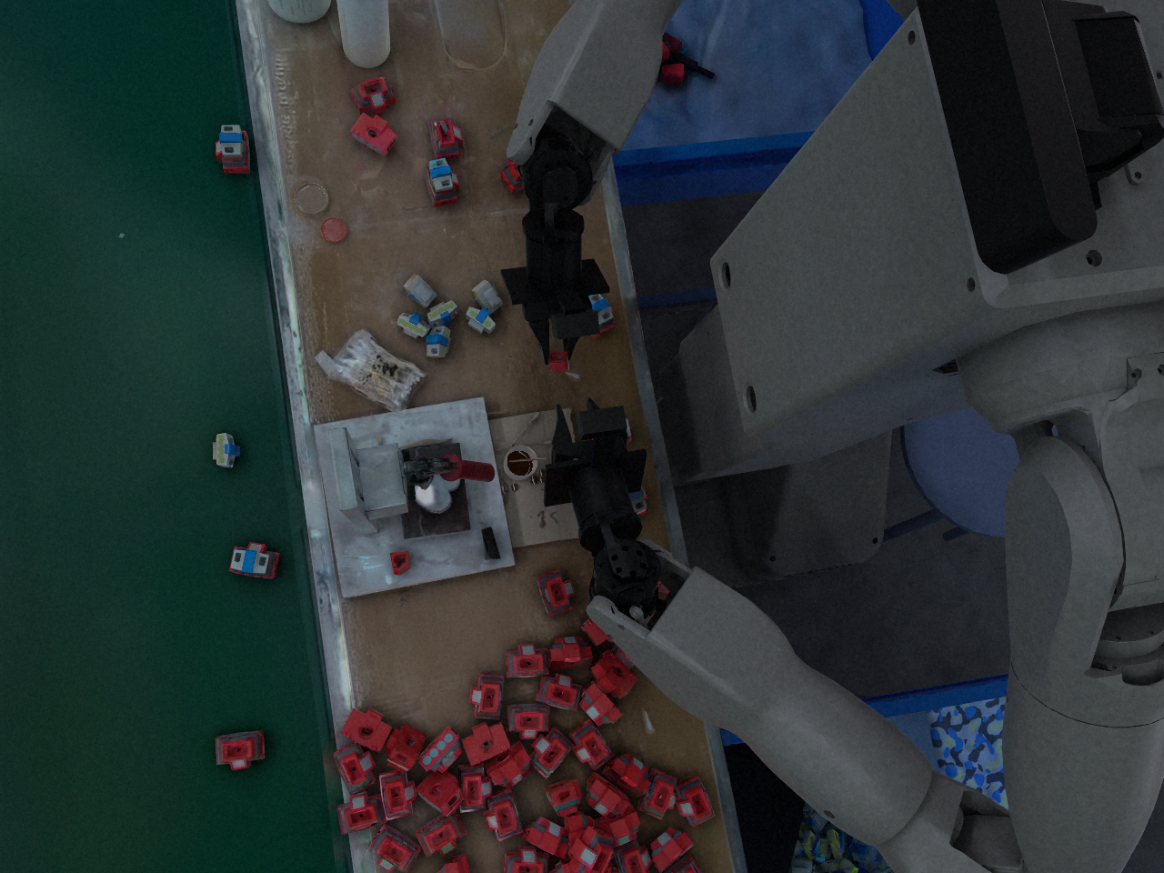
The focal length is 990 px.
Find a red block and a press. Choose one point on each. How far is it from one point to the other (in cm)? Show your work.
Red block: at (370, 135), depth ~ 120.5 cm
Press: at (391, 519), depth ~ 113.1 cm
Offset in the image plane ~ 46.5 cm
Depth offset = 120.5 - 113.1 = 7.4 cm
Straight-line distance = sqrt(offset in the image plane**2 + depth offset**2) = sqrt(46.5**2 + 7.4**2) = 47.1 cm
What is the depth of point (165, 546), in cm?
110.8
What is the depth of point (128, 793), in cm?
105.9
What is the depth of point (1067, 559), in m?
0.622
